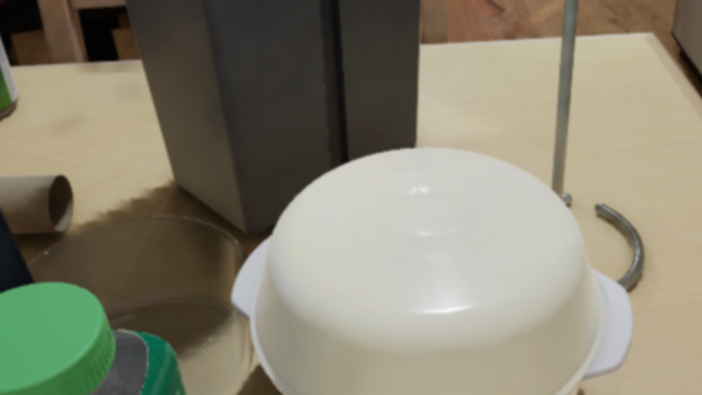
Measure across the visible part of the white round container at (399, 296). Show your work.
Real span ~ 18.9 cm
Endpoints: (252, 296), (602, 296)
Span in the image = 602 - 252 = 350 px
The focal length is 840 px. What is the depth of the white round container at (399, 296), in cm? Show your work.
Depth = focal length * real span / span in the image = 840 * 18.9 / 350 = 45.4 cm
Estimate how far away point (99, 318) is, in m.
0.320
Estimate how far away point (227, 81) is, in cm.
58.4
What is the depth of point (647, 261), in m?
0.642
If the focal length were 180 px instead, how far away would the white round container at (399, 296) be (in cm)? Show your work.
Depth = focal length * real span / span in the image = 180 * 18.9 / 350 = 9.7 cm
